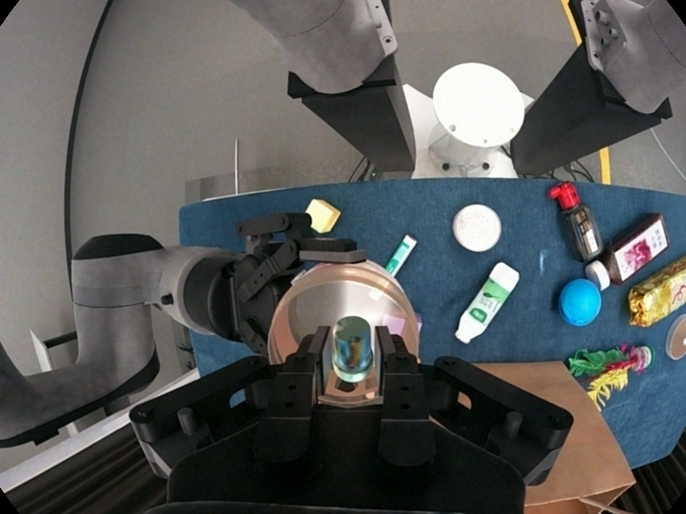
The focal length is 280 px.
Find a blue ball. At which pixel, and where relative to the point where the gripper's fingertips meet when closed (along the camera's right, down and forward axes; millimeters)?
(577, 295), offset (295, 2, 130)

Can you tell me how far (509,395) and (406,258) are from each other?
1.073 ft

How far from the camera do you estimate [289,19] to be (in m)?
0.215

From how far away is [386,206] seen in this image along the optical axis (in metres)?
0.393

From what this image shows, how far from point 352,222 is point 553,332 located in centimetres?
35.0

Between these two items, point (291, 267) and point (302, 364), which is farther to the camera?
point (291, 267)

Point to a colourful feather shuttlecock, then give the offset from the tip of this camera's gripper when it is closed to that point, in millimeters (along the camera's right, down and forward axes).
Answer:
(612, 359), offset (419, 114, 138)

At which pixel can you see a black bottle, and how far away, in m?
(577, 239), 0.283 m

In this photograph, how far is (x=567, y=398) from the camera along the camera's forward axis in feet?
0.785

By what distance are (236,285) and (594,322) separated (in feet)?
1.601

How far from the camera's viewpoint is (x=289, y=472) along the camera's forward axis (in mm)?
45

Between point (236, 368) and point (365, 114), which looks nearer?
point (236, 368)

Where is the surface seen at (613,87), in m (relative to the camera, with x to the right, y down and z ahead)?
(0.410, -0.258, 0.234)

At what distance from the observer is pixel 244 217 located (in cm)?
46.9

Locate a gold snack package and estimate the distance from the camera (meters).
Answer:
(663,291), 0.221 meters

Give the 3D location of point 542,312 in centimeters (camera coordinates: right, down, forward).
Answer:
(29.1, 8.1, 33.8)

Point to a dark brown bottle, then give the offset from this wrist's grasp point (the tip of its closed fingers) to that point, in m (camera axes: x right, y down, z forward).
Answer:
(618,255), offset (0.368, -0.050, 0.112)

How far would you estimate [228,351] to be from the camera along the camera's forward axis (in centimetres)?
52.4

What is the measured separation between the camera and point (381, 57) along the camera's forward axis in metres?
0.338

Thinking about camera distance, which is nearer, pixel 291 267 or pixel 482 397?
pixel 482 397

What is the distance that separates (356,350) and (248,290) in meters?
0.101

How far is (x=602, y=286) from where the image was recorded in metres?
0.271
